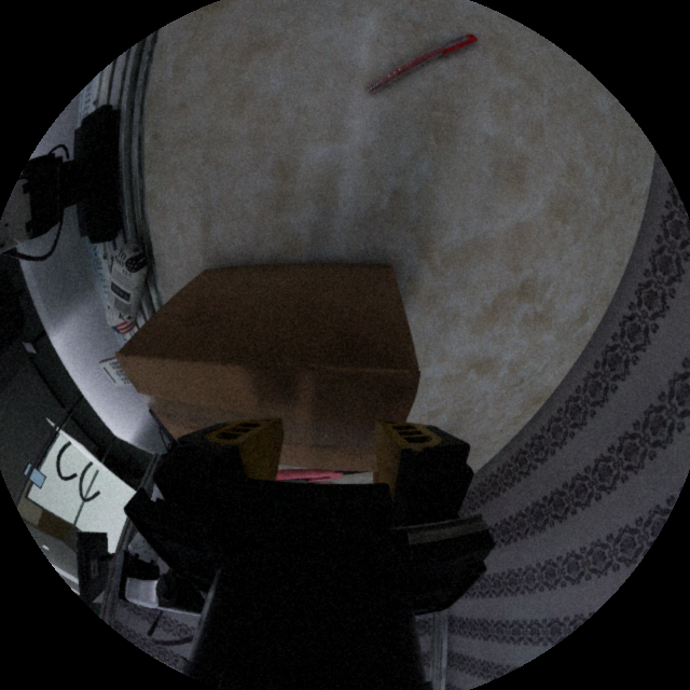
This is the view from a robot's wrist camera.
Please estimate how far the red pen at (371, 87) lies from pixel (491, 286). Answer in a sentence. The real-world distance between the red pen at (371, 87) and pixel (491, 286) is approximately 25.4 cm.
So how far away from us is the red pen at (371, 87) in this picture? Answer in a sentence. The estimated depth of the red pen at (371, 87) from the camera is 14.2 cm.
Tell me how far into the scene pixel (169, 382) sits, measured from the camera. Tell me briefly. The camera depth at pixel (169, 382) is 15.5 cm.
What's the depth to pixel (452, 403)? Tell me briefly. Pixel (452, 403) appears at a camera distance of 39.9 cm.
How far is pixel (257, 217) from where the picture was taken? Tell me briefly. In camera coordinates, pixel (257, 217) has a depth of 23.6 cm.
